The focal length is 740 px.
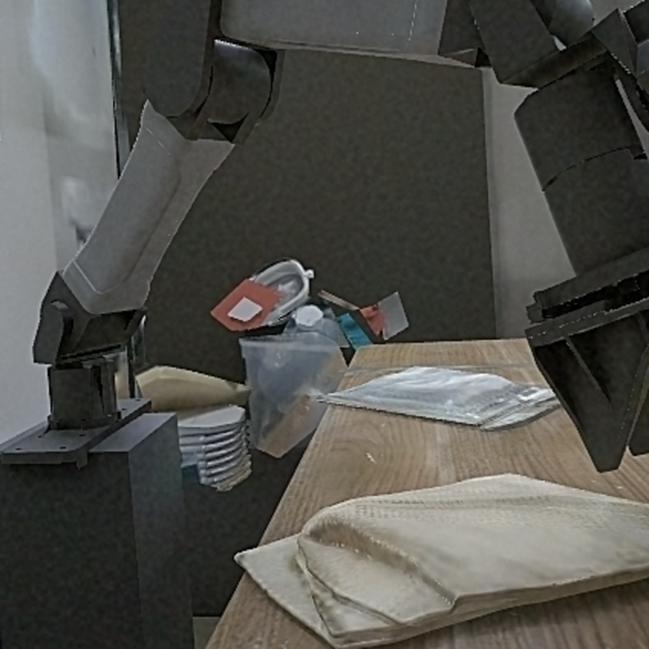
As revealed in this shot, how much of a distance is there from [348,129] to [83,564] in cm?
180.4

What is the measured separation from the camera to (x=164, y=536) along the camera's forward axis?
2.417 ft

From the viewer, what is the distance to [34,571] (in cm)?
67.6

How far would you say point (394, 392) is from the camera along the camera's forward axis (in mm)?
758

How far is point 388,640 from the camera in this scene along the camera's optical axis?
319 mm

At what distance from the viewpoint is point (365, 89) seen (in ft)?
7.320

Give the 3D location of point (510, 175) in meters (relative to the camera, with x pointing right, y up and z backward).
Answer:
(0.578, 0.467, -2.300)

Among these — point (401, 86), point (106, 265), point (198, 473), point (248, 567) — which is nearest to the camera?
point (248, 567)

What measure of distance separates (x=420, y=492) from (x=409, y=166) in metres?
1.920

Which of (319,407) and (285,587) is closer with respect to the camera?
(285,587)

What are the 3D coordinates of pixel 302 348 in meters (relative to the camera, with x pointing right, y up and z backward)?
(-0.057, -0.057, -1.869)

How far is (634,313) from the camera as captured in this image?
374 millimetres

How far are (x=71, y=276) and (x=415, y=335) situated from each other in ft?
5.681

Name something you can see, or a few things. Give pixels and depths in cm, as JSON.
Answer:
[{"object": "folded beige cloth", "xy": [383, 593], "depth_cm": 33.8}, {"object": "silver zip bag", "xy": [438, 400], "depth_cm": 71.5}]

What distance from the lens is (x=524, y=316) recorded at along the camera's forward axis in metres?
2.350

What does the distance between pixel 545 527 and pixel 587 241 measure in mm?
148

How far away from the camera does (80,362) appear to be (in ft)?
2.287

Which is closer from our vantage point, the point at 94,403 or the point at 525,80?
the point at 525,80
